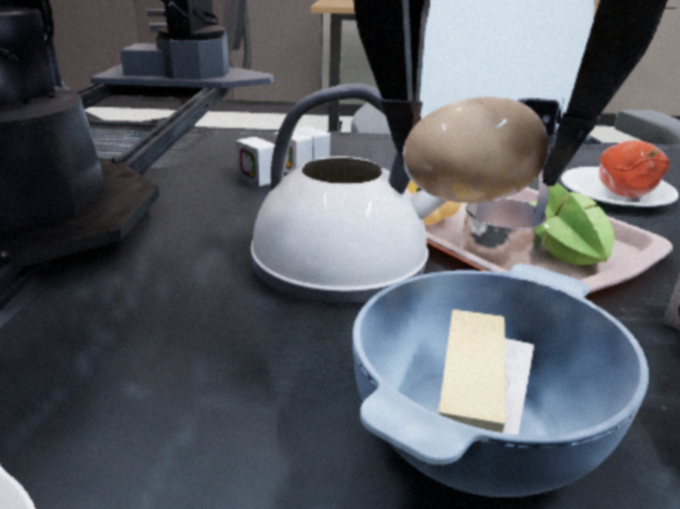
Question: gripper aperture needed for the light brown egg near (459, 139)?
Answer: 5.7 cm

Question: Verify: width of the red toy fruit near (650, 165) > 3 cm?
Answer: yes

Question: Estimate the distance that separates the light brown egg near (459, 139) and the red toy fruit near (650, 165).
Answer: 37.0 cm

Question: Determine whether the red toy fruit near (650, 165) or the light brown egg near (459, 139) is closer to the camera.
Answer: the light brown egg

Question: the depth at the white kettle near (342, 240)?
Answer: 35.4 cm

